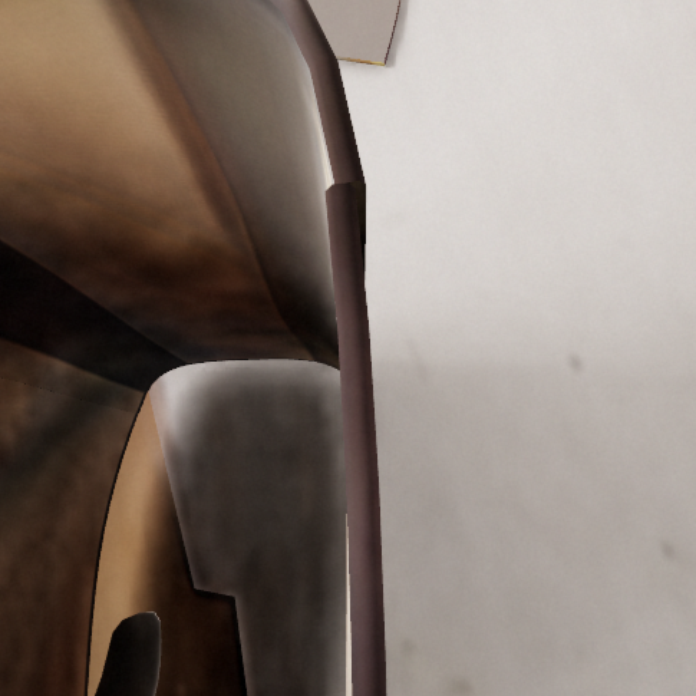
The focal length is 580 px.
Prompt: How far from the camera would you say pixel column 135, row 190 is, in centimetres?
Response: ~11.3 cm

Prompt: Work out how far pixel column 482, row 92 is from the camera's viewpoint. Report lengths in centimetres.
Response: ~31.3 cm

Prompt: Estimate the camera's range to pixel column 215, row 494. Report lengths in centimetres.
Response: ~27.2 cm

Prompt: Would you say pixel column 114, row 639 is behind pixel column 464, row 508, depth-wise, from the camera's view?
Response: No

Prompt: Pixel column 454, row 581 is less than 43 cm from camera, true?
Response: Yes

